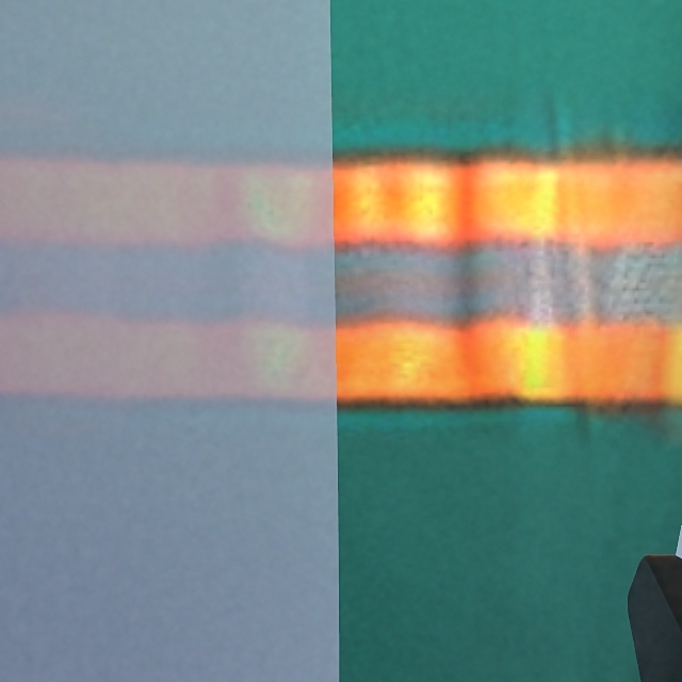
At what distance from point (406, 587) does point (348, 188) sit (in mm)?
98

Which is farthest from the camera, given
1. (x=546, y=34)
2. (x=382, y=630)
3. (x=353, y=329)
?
(x=382, y=630)

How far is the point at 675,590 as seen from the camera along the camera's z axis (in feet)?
0.289

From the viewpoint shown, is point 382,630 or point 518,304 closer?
point 518,304

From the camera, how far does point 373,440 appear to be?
0.595 ft

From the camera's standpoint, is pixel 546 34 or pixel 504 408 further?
pixel 504 408

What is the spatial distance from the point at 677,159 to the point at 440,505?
3.60 inches

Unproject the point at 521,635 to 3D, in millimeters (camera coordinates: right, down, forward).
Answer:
(45, 74, 199)

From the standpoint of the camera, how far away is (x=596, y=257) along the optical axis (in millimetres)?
167

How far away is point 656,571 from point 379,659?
0.126 m

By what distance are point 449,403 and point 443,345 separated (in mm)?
14

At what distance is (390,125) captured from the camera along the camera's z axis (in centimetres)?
15.9

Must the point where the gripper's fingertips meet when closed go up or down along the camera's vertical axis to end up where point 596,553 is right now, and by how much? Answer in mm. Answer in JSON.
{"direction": "down", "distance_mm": 22}

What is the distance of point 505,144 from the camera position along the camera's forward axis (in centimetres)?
16.0

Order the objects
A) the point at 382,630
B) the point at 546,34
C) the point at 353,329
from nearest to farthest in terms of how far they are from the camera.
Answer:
1. the point at 546,34
2. the point at 353,329
3. the point at 382,630

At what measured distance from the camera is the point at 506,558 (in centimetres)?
19.1

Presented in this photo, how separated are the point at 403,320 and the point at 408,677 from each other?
0.315 feet

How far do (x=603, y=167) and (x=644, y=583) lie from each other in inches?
3.70

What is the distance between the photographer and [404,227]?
16.5 cm

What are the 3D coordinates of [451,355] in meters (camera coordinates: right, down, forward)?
(0.024, 0.003, 0.174)

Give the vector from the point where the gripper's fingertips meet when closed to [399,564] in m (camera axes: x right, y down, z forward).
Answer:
(0.018, 0.025, 0.094)

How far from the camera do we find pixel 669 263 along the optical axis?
167 millimetres

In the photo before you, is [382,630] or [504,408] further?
[382,630]

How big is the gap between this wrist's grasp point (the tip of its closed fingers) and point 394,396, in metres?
0.083

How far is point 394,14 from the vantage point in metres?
0.152

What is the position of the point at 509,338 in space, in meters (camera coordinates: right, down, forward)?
(0.037, -0.001, 0.173)
